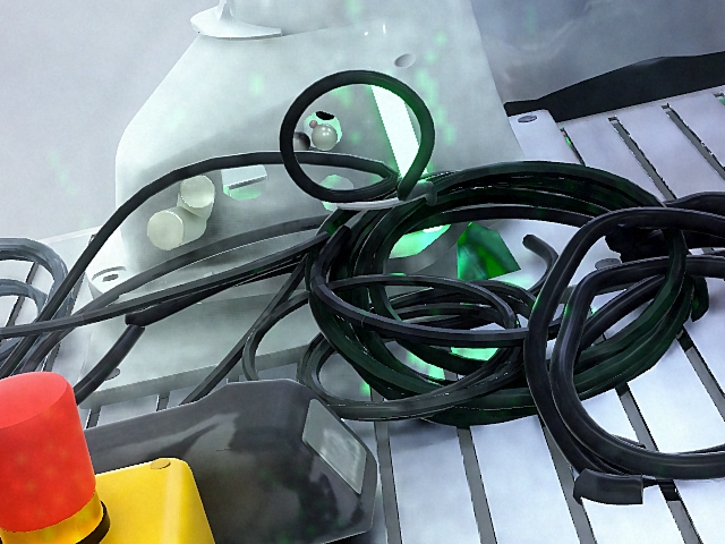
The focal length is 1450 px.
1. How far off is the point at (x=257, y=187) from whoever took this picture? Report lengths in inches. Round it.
31 in
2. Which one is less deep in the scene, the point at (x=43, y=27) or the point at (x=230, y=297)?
the point at (x=230, y=297)
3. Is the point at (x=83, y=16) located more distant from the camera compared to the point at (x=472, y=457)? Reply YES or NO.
YES
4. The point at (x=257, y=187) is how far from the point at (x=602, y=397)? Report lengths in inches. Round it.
12 in
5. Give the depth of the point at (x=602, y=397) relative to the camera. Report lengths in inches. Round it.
21 in
